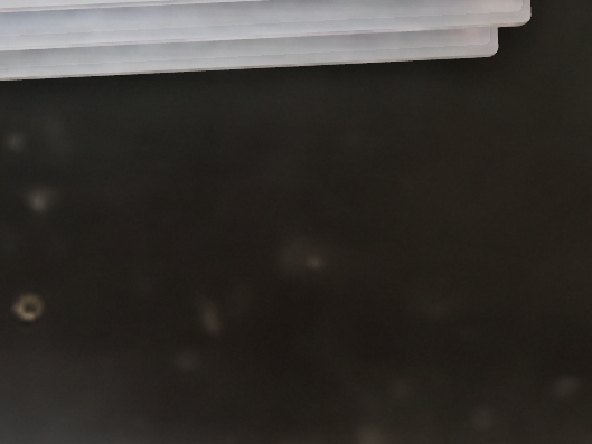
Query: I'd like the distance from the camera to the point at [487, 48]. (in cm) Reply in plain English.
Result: The depth of the point at [487, 48] is 18.8 cm.
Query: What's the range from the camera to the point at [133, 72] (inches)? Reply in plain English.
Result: The depth of the point at [133, 72] is 7.3 in.
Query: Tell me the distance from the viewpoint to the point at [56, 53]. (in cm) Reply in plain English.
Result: From the viewpoint of this photo, the point at [56, 53] is 18.4 cm away.
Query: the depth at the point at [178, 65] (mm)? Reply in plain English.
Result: Looking through the camera, the point at [178, 65] is about 185 mm away.
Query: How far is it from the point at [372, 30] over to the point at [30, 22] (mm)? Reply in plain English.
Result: As the crow flies, the point at [372, 30] to the point at [30, 22] is 53 mm.
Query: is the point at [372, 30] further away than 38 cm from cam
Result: No
